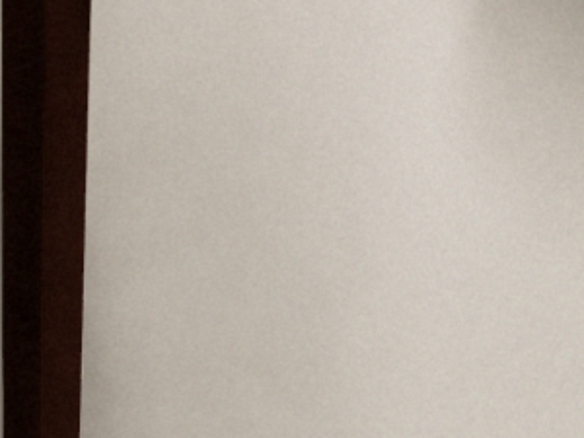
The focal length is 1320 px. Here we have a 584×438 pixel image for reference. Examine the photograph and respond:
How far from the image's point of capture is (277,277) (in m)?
0.205

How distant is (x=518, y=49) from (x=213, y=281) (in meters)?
0.056

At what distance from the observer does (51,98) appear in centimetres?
11.6

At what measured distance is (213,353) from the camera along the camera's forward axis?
0.208 m

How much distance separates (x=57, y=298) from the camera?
0.123 meters

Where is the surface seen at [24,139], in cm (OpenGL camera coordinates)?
(-2.4, 0.7, -11.7)

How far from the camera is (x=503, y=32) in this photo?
0.643 feet

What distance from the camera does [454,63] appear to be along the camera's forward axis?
0.645 ft

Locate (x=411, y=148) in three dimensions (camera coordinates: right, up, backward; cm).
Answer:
(1.7, 1.0, -20.0)

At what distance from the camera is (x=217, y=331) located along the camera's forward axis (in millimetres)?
207

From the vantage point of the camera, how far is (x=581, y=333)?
21.4 centimetres

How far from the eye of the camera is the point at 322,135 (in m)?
0.198

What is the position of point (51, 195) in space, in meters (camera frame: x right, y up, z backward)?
(-0.022, 0.002, -0.119)
